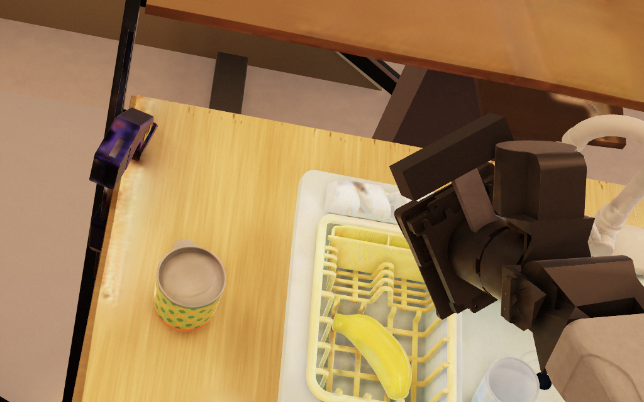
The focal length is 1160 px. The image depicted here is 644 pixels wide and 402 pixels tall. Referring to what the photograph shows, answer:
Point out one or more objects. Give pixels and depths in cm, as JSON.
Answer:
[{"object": "yellow toy banana", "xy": [374, 336], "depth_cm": 105.6}, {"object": "can", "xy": [177, 296], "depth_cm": 105.2}, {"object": "yellow dish rack", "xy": [362, 236], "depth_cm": 109.0}]

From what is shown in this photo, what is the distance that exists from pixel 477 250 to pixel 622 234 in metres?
0.340

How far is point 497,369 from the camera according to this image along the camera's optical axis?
3.473ft

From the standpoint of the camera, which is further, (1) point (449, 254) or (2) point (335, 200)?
(2) point (335, 200)

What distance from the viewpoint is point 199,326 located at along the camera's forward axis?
108.7 centimetres

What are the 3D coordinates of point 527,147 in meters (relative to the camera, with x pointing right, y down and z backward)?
(0.144, -0.038, -0.813)

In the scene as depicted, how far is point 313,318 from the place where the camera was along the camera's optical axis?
102.5 centimetres

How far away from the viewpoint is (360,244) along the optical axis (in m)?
1.076

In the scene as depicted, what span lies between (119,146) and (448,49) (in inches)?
14.59

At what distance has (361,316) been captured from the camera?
1.066 m

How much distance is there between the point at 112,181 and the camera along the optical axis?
3.626 ft

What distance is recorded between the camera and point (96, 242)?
121.4cm

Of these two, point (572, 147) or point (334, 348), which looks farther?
point (334, 348)

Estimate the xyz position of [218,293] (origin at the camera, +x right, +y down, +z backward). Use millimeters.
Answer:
(-95, 85, -1063)

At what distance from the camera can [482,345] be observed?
1122mm

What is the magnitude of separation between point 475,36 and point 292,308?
1.316 ft

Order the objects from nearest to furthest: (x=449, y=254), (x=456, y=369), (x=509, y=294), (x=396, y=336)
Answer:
1. (x=509, y=294)
2. (x=449, y=254)
3. (x=456, y=369)
4. (x=396, y=336)

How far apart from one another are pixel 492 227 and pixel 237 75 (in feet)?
4.475
